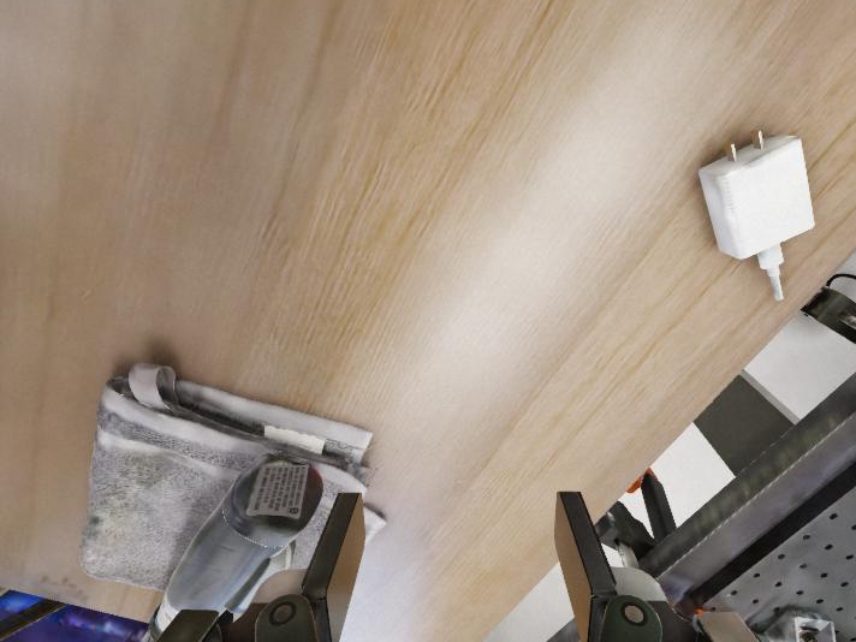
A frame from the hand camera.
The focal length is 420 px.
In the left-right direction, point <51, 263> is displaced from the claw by 226 mm to the left.
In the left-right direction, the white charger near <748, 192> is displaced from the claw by 138 mm to the right.
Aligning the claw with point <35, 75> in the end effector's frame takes 196 mm to the left and 158 mm up.
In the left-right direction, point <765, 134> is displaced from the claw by 154 mm to the right.
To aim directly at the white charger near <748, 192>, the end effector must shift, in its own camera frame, up.
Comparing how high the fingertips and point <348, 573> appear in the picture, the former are higher.
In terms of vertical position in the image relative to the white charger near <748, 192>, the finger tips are further down.
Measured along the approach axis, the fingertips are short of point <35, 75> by 88 mm.
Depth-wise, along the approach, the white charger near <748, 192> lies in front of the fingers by 82 mm.
